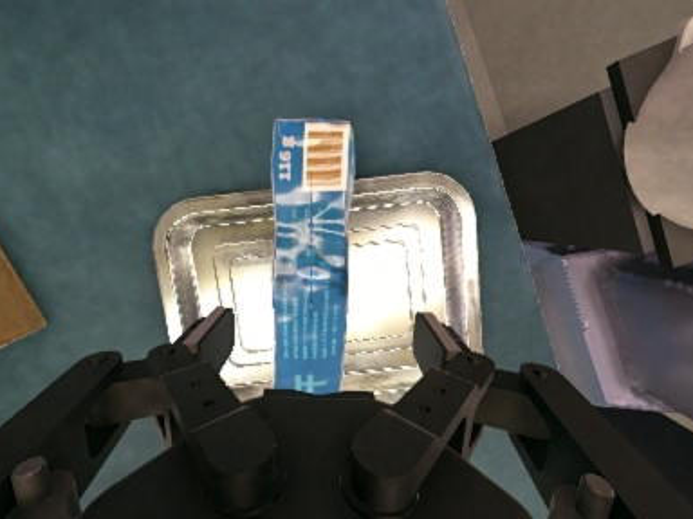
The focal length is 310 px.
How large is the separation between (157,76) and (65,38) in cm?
7.4

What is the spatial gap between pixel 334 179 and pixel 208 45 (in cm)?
16.1

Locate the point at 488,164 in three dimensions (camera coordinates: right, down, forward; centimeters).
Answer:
(11.3, -7.7, 25.8)

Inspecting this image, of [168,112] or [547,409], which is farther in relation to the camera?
[168,112]

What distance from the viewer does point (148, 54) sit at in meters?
0.231

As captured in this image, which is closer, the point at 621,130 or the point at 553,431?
the point at 553,431

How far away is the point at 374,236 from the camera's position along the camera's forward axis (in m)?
0.258

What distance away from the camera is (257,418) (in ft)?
0.207

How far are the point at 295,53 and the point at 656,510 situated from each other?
288mm

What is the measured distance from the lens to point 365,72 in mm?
243

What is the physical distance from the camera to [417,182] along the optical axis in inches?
9.28

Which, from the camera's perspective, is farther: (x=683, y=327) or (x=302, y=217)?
(x=683, y=327)

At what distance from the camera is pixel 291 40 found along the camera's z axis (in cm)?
23.6

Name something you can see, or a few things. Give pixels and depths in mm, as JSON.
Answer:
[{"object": "blue biscuit box", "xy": [302, 310], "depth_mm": 204}]

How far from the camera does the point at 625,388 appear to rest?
0.466 m

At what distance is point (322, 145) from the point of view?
179mm

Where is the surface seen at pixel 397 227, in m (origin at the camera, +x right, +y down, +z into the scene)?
(0.041, -0.026, 0.258)

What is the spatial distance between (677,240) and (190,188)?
39.6 cm
